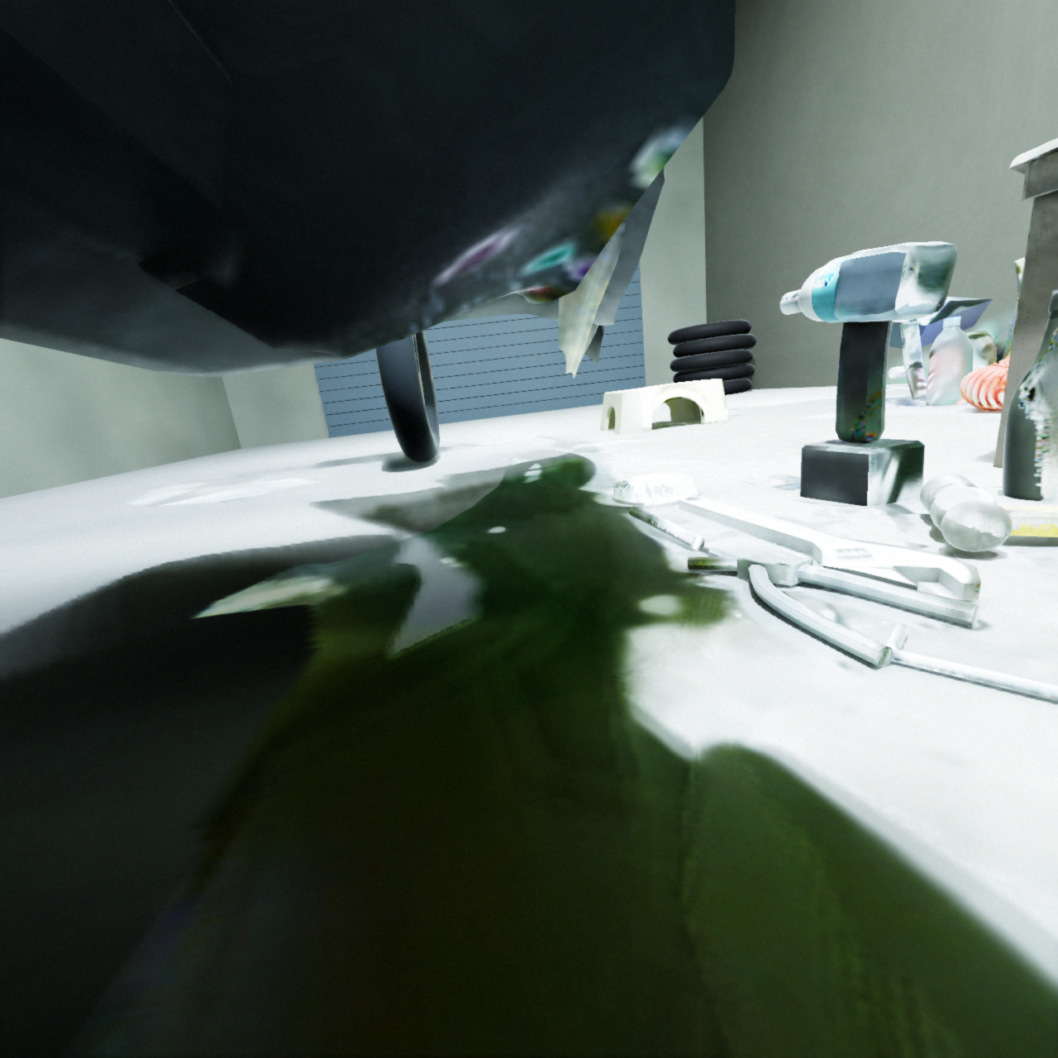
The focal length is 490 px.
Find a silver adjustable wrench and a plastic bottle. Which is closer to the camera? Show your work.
Silver adjustable wrench: at (967, 580), depth: about 30.8 cm
Plastic bottle: at (952, 364), depth: about 123.4 cm
Compare the depths: 30.8 < 123.4
Answer: silver adjustable wrench
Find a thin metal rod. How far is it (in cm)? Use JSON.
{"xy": [999, 681], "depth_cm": 22.5}
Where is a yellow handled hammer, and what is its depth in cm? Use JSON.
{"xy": [965, 503], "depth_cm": 36.6}
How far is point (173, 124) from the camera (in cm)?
13.1
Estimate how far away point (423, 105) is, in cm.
15.1
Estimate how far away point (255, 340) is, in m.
0.30
